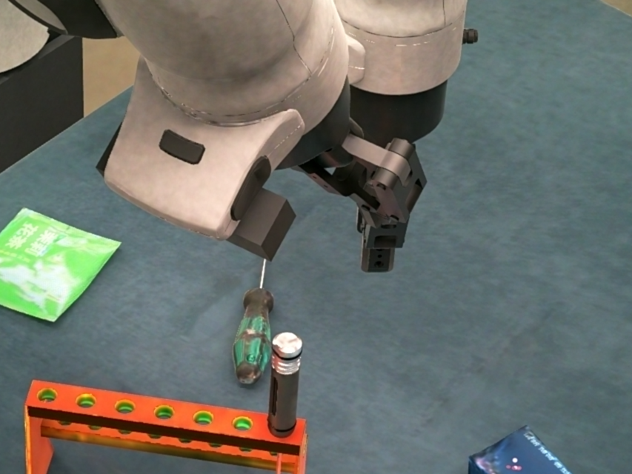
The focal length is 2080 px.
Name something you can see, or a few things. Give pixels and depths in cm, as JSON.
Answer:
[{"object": "green flat packet", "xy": [40, 278], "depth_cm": 152.1}, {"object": "orange rack", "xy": [40, 416], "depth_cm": 129.9}, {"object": "green handled screwdriver", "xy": [247, 342], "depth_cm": 146.0}]

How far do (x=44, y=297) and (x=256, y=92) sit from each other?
2.090ft

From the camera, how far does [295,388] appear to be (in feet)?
4.131

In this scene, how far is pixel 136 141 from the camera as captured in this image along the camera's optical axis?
0.939 metres

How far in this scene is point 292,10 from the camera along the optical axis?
0.858 m

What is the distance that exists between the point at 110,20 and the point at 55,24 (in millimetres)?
30

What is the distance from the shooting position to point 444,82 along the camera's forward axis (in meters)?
1.308

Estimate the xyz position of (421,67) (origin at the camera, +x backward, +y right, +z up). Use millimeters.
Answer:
(-1267, 64, 103)

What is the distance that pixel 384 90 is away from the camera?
4.188 ft

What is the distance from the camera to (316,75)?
91.9 centimetres

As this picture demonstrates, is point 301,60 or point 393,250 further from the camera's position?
point 393,250

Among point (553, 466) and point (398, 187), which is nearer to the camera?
point (398, 187)

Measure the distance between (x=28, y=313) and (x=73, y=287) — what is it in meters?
0.042

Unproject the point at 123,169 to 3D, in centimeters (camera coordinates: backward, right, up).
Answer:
(-94.1, -8.7, 3.0)

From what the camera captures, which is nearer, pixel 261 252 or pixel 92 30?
pixel 92 30

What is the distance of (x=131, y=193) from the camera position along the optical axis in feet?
3.086

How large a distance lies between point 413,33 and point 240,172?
0.348 meters

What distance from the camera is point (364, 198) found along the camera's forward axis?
1.061m
